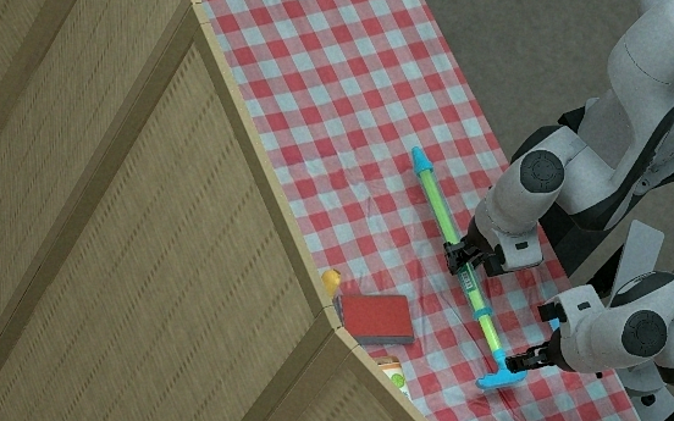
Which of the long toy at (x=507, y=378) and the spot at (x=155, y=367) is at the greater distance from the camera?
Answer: The long toy at (x=507, y=378)
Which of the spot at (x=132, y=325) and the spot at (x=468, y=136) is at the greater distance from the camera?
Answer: The spot at (x=468, y=136)
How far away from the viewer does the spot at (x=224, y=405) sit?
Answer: 3.68 metres
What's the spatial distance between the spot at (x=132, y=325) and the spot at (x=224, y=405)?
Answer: 0.27 metres
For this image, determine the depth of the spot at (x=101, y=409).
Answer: 4.07 metres
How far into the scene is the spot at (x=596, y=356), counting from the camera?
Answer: 4.19 metres
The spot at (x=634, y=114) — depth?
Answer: 4.21 metres
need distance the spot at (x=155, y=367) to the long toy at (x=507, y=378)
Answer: 0.80 metres
